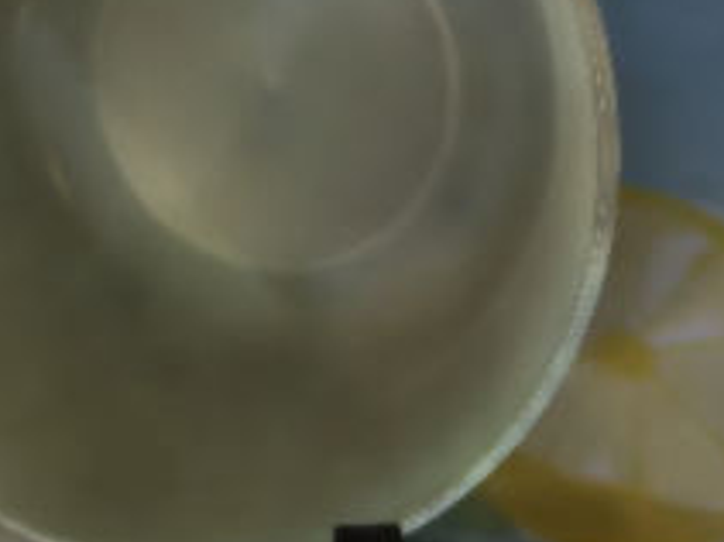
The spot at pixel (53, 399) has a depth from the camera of 295mm.
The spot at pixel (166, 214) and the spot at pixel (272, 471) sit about 60mm from each other.
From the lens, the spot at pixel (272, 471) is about 285mm away.
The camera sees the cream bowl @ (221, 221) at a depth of 313mm.
